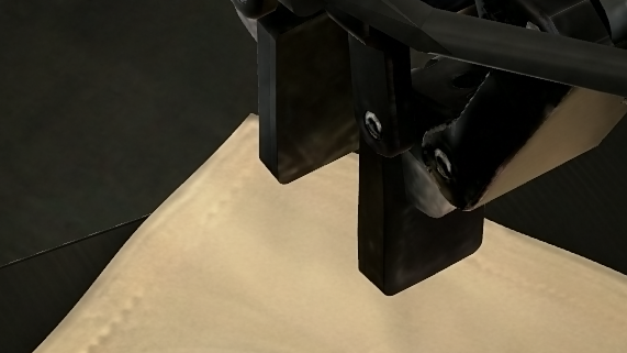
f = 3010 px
From this vantage point, how far off is the spot at (260, 54) in inches? Leave out the unit.
20.5
the depth at the spot at (573, 162) in inches? Leave out the unit.
25.9
Where along the depth axis is the spot at (86, 79), counting from the camera in inches? Leave out the unit.
81.6
Need the closer of the spot at (147, 46) and the spot at (287, 267) to the camera.
spot at (287, 267)
Tell me the distance from the viewpoint to the spot at (69, 155). Measure in inches. Leave out the unit.
79.7
What's the z-distance of the spot at (467, 214) from the camera in inches? Leave out the unit.
20.4
